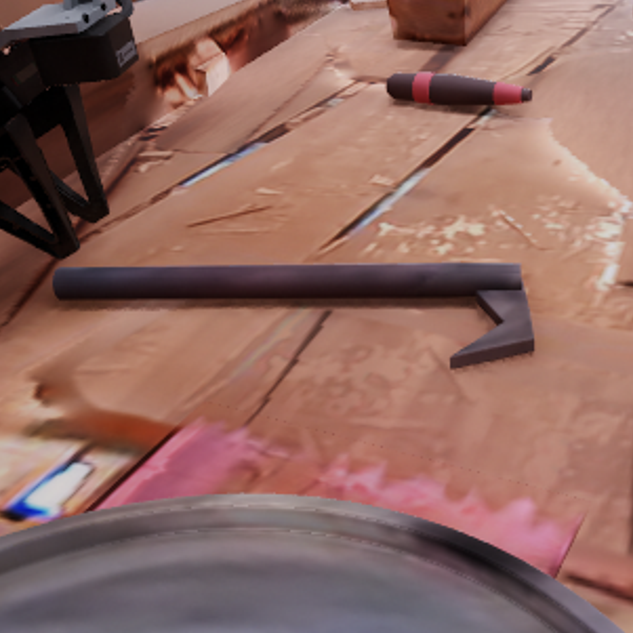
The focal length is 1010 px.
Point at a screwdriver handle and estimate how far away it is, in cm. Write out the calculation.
Position in the image: (495, 95)
Opposite edges: (386, 90), (532, 90)
Apparent size = 532 − 386 = 146 px
Actual size ≈ 13.5 cm
Distance from the camera = focal length × actual size ÷ apparent size = 1010 × 13.5 ÷ 146 = 93.4 cm
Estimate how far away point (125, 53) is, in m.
0.512
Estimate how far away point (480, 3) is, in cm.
112.9
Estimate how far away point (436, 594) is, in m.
0.364
